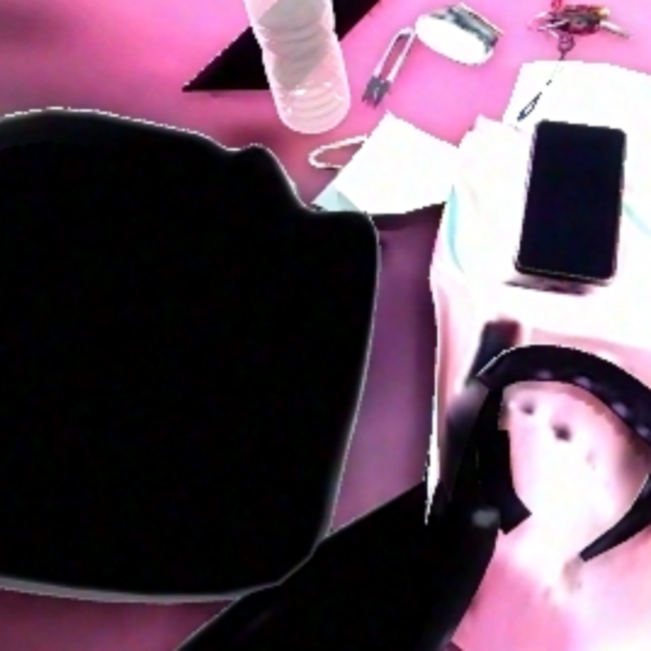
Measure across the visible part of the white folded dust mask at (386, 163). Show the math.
Actual span ≈ 12.1 cm
Opposite edges: (321, 167), (453, 159)
Apparent span = √((453 - 321)² + (167 - 159)²) = 132 px
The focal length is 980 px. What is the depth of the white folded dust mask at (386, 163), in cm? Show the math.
Depth = focal length × actual span / apparent span = 980 × 12.1 / 132 = 89.8 cm
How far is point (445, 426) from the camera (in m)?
0.725
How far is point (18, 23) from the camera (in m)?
1.050
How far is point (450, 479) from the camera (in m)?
0.708
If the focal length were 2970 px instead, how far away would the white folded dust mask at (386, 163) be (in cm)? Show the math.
Depth = focal length × actual span / apparent span = 2970 × 12.1 / 132 = 272.2 cm
